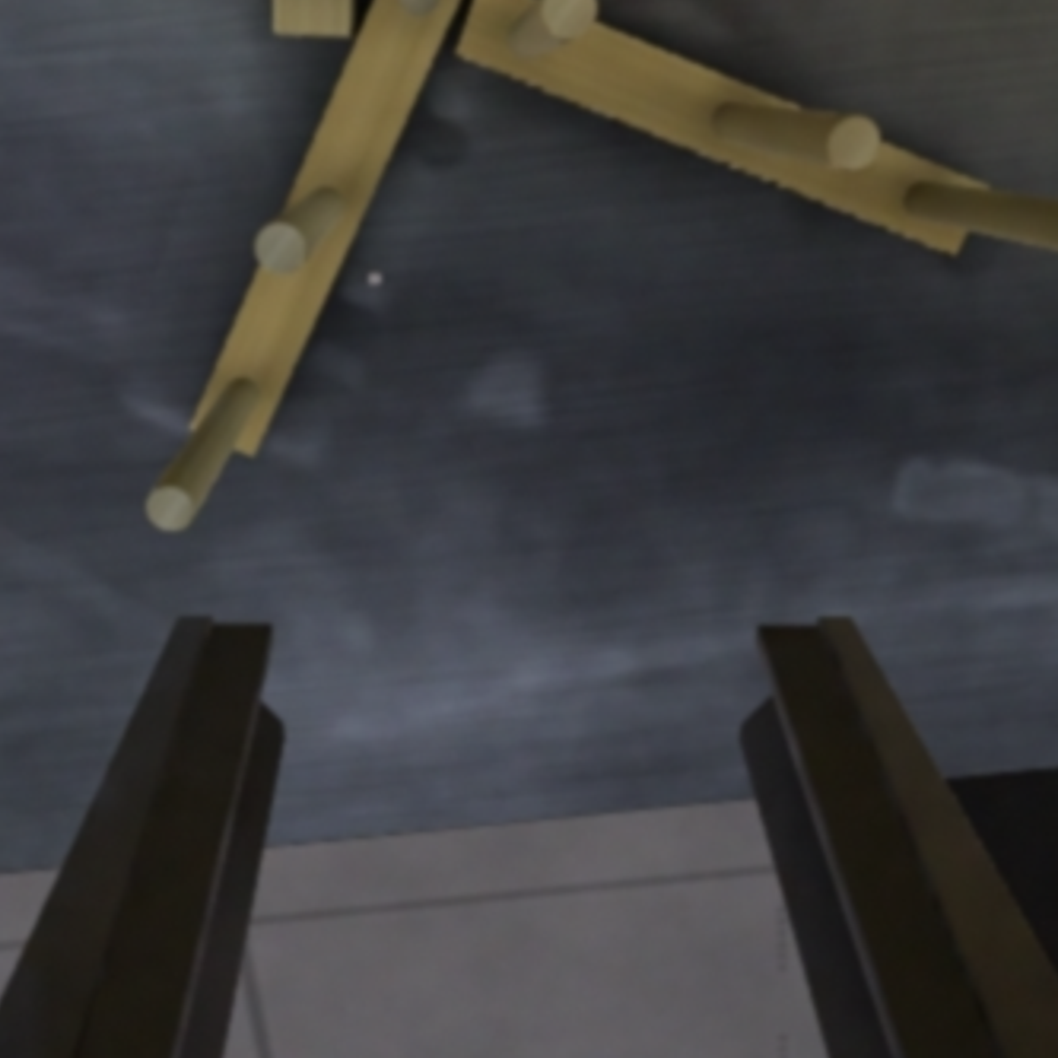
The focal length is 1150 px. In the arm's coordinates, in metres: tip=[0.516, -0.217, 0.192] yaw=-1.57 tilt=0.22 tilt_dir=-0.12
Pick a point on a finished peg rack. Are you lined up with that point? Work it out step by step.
Finished peg rack: at (687, 119)
Going straight down, the gripper lands at: (472, 368)
Error right in the image ≈ 0.052 m
Error up in the image ≈ 0.065 m
Image right, in the arm's axes = (cos(yaw), sin(yaw)) = (cos(-1.57), sin(-1.57)) = (0.001, -1.000)
Image up, in the arm's axes = (-sin(yaw), cos(yaw)) = (1.000, 0.001)
Move = error right · image right + error up · image up = 0.052 · (0.001, -1.000) + 0.065 · (1.000, 0.001) = (0.065, -0.052) m
Goal = tip + move = (0.516, -0.217) + (0.065, -0.052) = (0.581, -0.269) m
Length of the move = √(0.065² + (-0.052)²) = 0.083 m
Lined up (within 0.02 m)? 0.083 ≥ 0.02, so no
